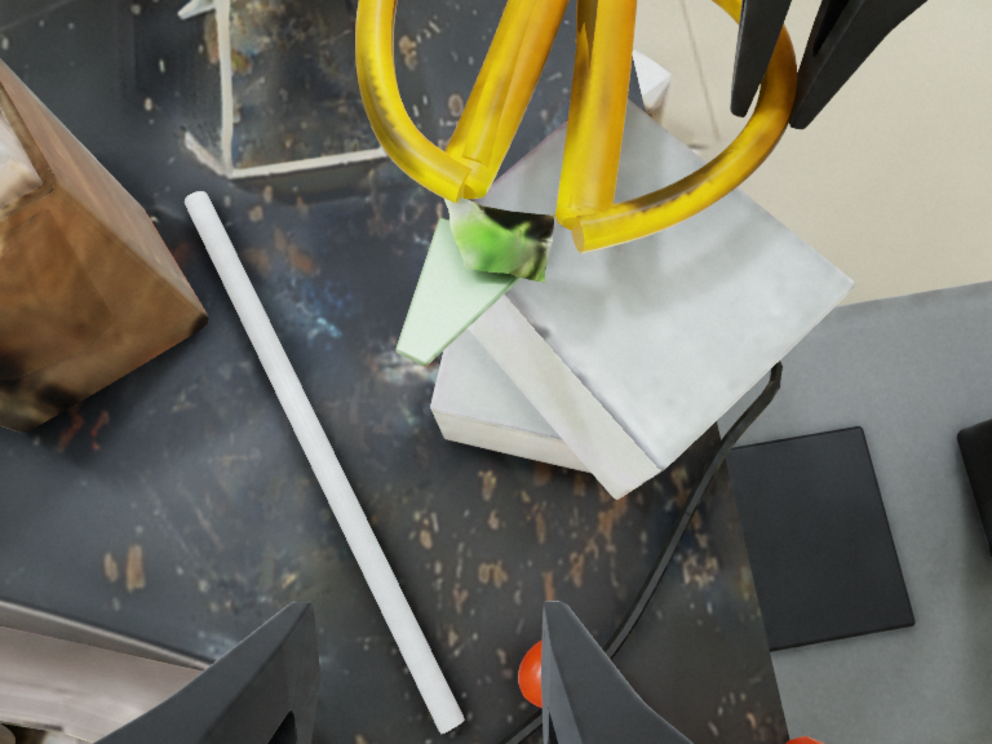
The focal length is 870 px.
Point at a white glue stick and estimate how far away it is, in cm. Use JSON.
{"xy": [295, 408], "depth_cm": 34.7}
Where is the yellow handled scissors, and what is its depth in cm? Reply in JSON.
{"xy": [474, 246], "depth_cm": 18.1}
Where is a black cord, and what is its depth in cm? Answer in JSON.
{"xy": [756, 407], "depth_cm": 35.8}
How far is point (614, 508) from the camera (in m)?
0.35
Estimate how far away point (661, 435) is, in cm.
20.7
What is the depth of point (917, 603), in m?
0.85
